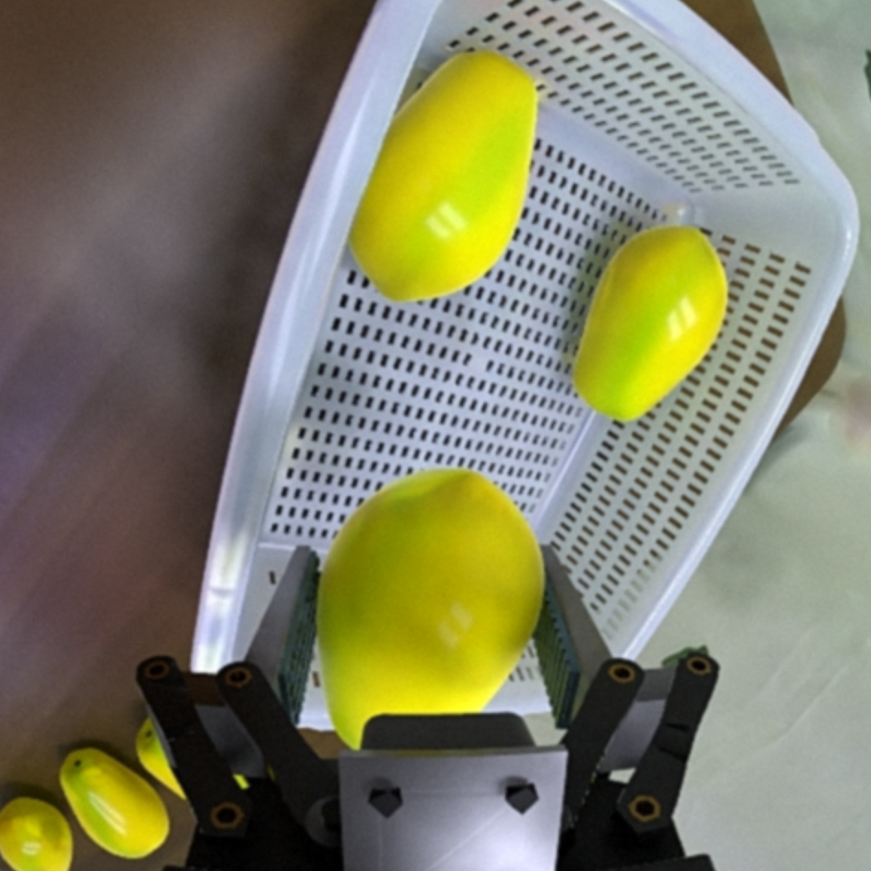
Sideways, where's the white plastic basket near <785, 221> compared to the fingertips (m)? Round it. right 0.19
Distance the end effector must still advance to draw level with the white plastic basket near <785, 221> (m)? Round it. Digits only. 0.11
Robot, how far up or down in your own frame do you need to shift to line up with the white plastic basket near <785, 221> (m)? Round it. up 0.13
